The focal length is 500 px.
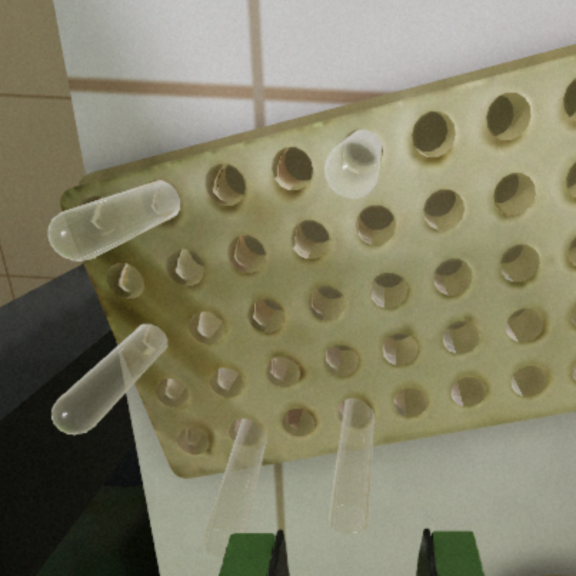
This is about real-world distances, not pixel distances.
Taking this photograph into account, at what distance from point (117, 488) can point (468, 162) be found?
3.335 feet

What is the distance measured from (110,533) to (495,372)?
0.899m

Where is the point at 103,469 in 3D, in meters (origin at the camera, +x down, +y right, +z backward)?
(0.176, -0.172, -0.500)

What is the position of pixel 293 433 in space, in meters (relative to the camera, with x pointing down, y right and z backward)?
(0.055, 0.003, -0.186)

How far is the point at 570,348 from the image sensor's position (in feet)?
0.508

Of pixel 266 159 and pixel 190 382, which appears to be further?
pixel 190 382

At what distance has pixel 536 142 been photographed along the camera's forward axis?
0.453 feet

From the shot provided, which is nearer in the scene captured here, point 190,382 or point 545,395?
point 545,395

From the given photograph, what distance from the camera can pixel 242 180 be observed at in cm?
18.0

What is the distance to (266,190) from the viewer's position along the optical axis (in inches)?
6.21

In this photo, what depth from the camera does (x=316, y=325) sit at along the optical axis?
6.66 inches

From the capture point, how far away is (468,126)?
0.141m

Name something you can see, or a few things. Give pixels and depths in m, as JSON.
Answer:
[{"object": "clear tube", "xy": [345, 503], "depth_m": 0.129}]

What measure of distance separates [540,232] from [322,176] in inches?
2.69

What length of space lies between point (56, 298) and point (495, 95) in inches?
21.86

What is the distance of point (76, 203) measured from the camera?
0.560 ft

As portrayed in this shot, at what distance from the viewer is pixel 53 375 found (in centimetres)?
43.0
